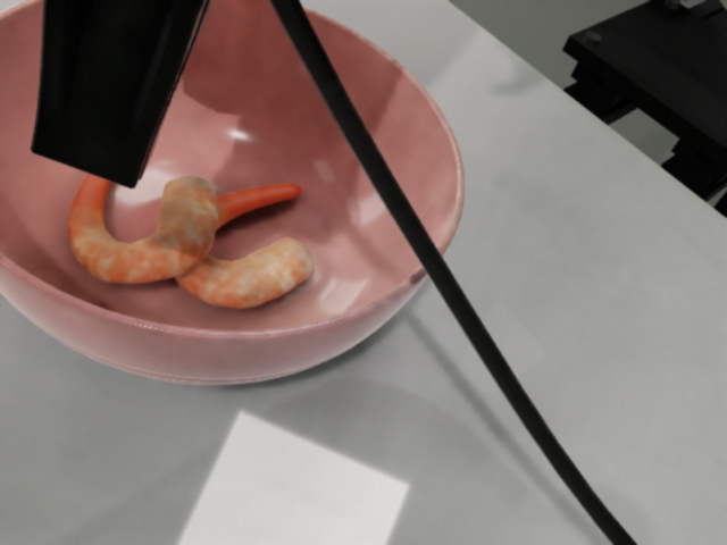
Operator: What's the depth to the shrimp at (100,251) in centimeters?
Robot: 21.4 cm
Operator: What's the depth to point (69,228) in centimeters?
Robot: 22.1 cm
Operator: What's the depth to point (316,351) in centimeters?
Robot: 17.7 cm
Operator: What's the depth to point (226,36) in centimeters?
Robot: 25.0 cm
Operator: What's the depth to point (408,111) in centimeters?
Robot: 23.6 cm
Operator: What's the depth to point (414,257) in centimeters?
Robot: 21.6 cm
Operator: What is the distance between point (226,36) and the shrimp at (100,251), measured point to point in centimeters?
Robot: 8.2 cm
